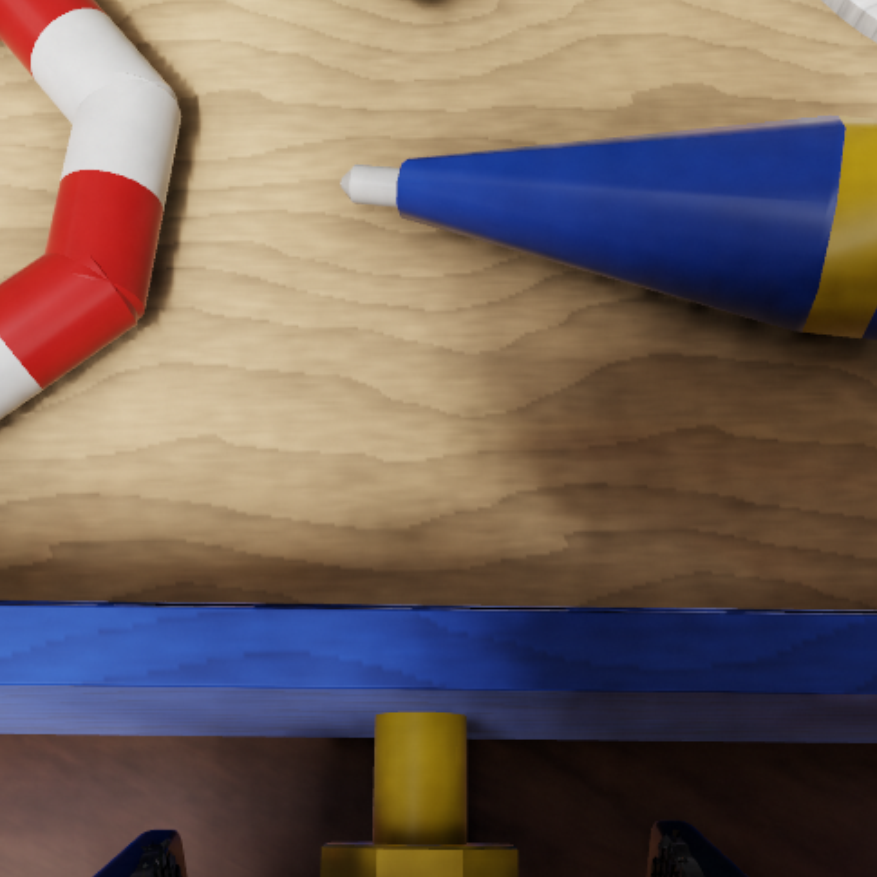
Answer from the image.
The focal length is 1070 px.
1. What's the fingertip-to-target distance if the target is the umbrella (mm)?
83
2. How far forward is pixel (x=203, y=559), measured from the fingertips along where the gripper points (mm)?
45
3. Quick one: is pixel (x=17, y=521) leftward of the tool tip?
yes
4. I need to line up with pixel (x=60, y=458). How far sideways (mm)?
left by 45
